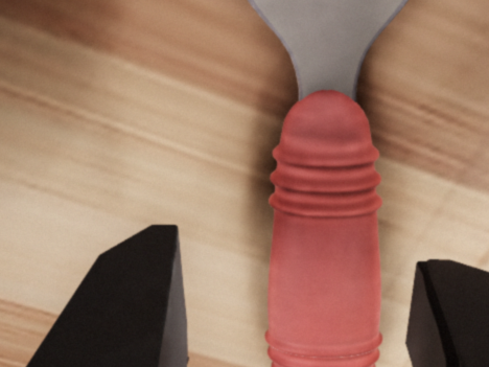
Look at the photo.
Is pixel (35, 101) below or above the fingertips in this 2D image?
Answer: above
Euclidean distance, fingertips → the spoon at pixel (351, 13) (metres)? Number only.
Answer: 0.04
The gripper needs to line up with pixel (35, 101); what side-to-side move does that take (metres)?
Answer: 0.04 to the left
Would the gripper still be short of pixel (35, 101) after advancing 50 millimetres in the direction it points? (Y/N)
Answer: N
